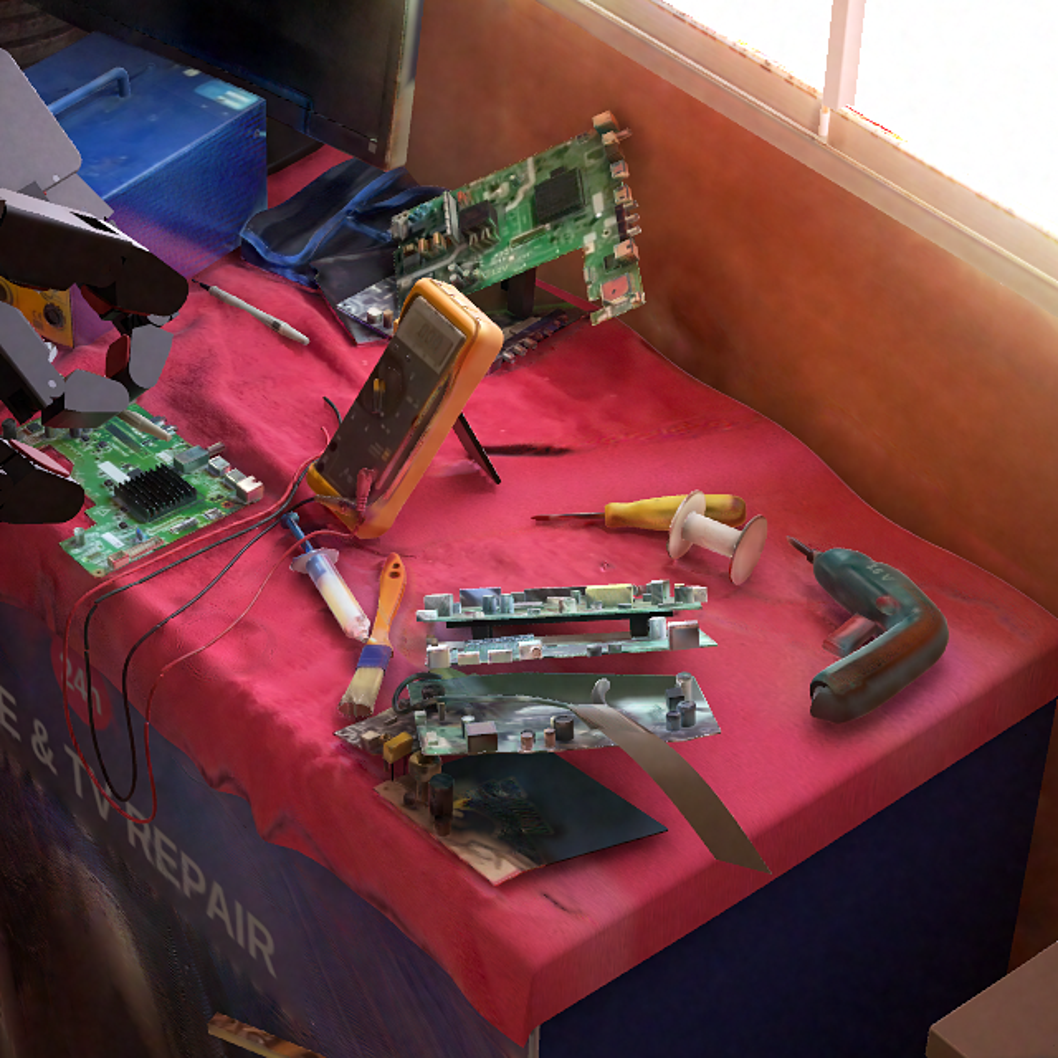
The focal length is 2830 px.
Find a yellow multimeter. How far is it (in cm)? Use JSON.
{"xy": [390, 447], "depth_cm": 212.0}
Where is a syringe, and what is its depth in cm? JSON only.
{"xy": [333, 584], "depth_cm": 207.6}
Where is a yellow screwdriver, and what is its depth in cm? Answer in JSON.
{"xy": [668, 506], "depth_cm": 216.3}
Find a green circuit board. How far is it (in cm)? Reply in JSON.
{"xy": [589, 210], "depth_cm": 234.8}
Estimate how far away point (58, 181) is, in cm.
214.2
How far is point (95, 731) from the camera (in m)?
2.149
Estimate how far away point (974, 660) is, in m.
2.067
